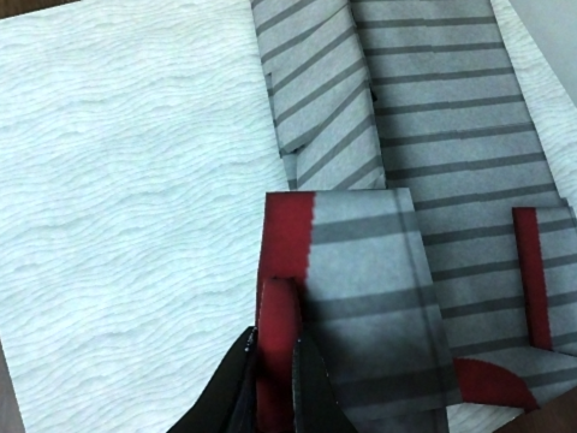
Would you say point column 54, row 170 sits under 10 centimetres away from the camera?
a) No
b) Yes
a
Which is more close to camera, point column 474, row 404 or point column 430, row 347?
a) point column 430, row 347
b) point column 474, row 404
a
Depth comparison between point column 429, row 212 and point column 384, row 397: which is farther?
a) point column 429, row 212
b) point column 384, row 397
a
